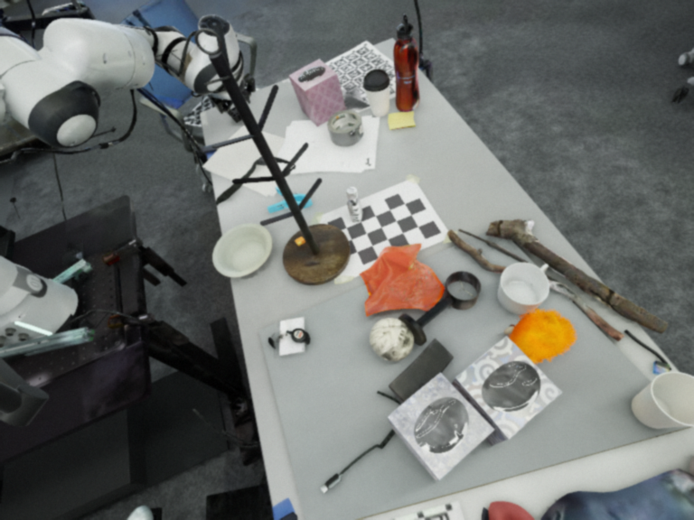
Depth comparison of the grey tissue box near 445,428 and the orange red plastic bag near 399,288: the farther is the orange red plastic bag.
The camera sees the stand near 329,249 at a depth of 36.6 inches.
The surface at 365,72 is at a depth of 51.2 inches.
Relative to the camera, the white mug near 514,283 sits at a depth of 31.4 inches.
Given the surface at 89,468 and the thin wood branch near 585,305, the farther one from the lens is the surface at 89,468.
